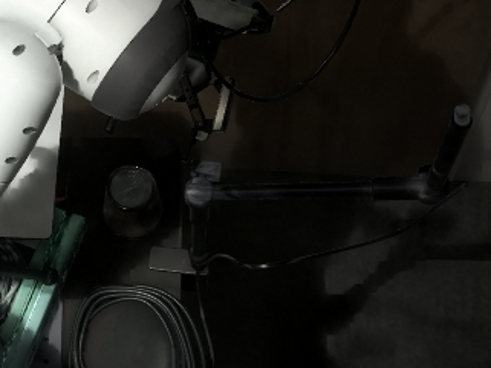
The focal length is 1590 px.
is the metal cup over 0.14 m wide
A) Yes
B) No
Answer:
B) No
